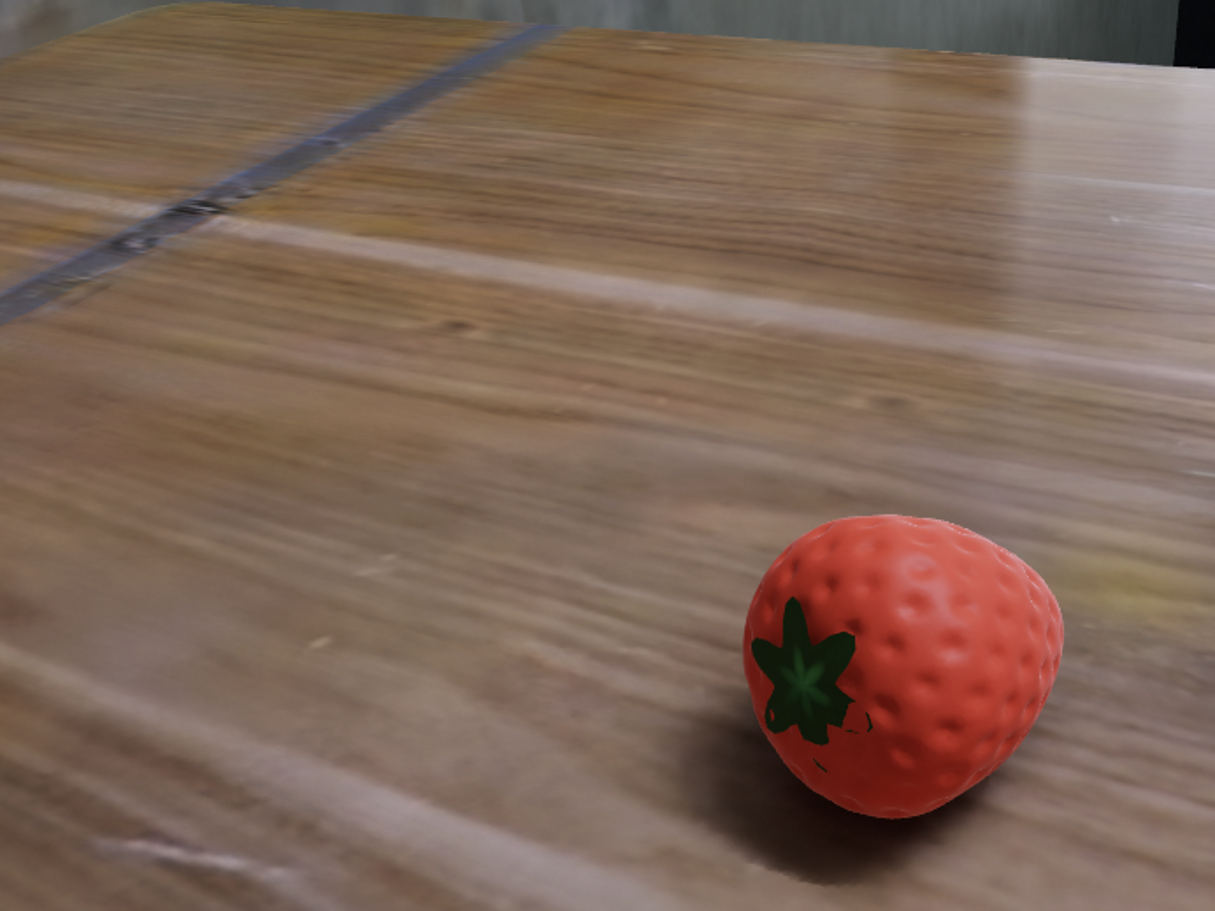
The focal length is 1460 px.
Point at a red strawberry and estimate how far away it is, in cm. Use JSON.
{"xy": [861, 639], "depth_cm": 18.9}
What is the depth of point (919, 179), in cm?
42.2
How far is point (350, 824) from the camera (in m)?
0.215
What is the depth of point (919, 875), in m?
0.198
